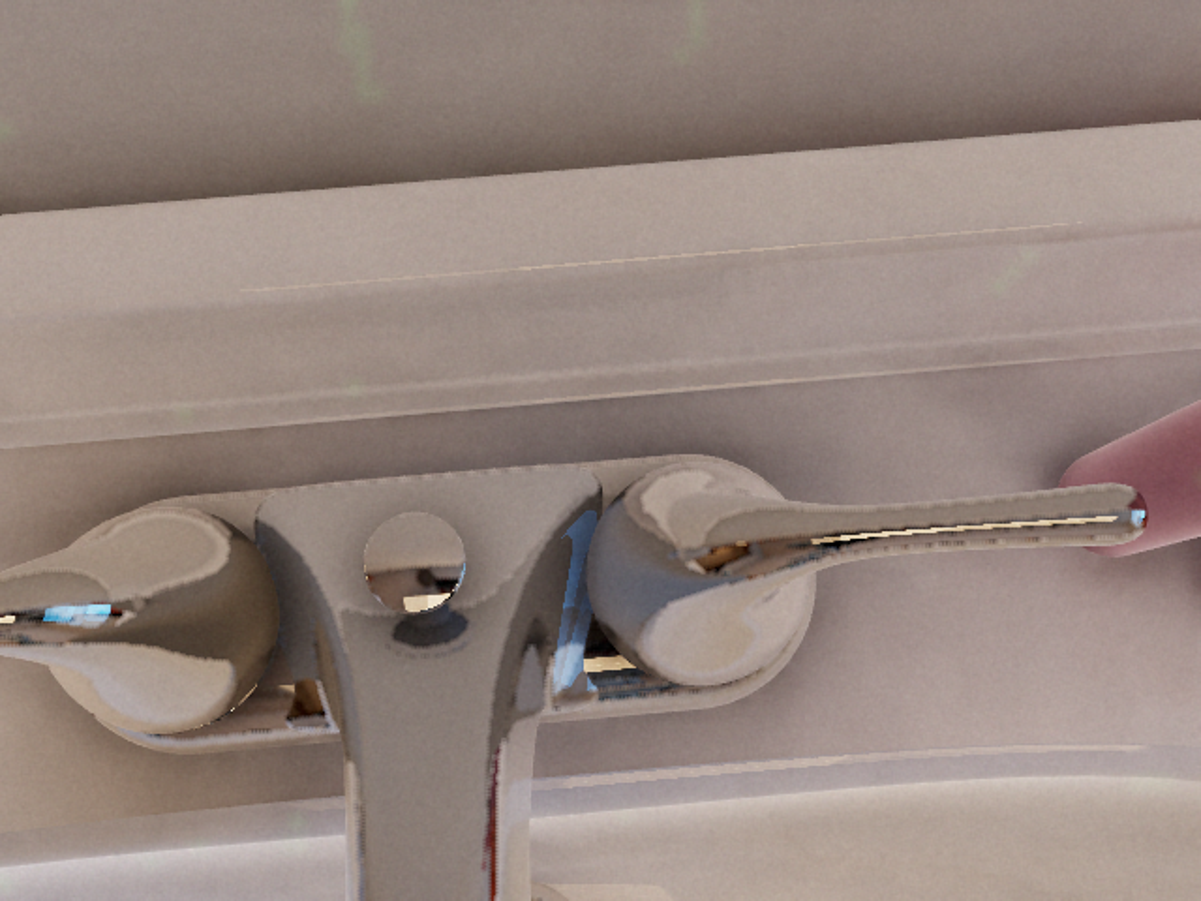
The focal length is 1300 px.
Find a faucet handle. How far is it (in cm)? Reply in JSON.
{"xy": [160, 629], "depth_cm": 21.3}
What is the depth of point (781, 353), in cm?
26.6
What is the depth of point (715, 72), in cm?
21.1
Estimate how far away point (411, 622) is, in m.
0.23
